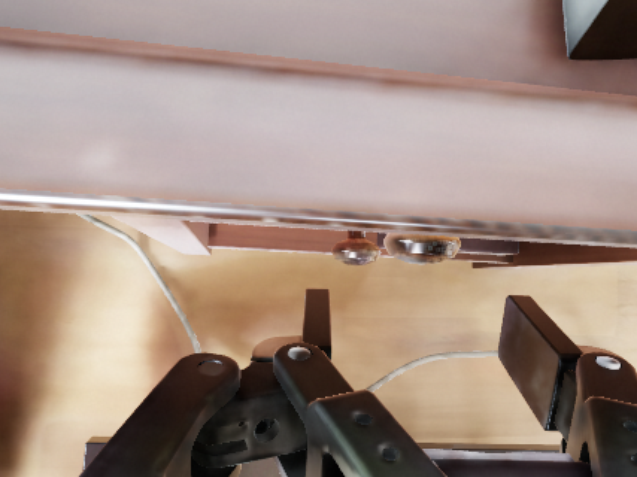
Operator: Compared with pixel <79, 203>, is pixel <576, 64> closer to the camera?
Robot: no
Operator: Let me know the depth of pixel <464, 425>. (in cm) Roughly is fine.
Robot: The camera is 78 centimeters from pixel <464, 425>.
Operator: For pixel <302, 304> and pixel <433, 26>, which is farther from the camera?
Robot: Pixel <302, 304>.
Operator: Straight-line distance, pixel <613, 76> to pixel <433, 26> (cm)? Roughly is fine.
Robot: Estimated: 4 centimeters.
